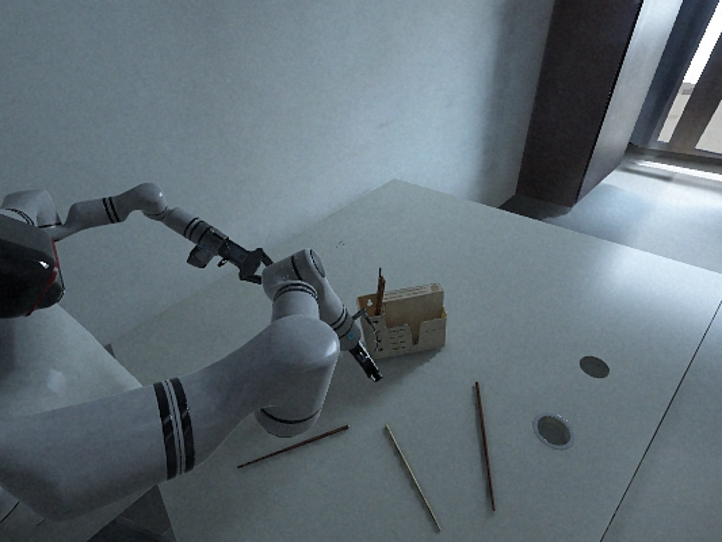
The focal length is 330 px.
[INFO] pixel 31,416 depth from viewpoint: 8 inches
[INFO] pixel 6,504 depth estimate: 9 inches
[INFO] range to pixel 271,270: 19 inches
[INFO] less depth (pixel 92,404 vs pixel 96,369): pixel 92,404
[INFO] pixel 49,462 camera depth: 7 inches
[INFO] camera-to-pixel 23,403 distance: 11 inches
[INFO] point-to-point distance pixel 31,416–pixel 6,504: 4 inches
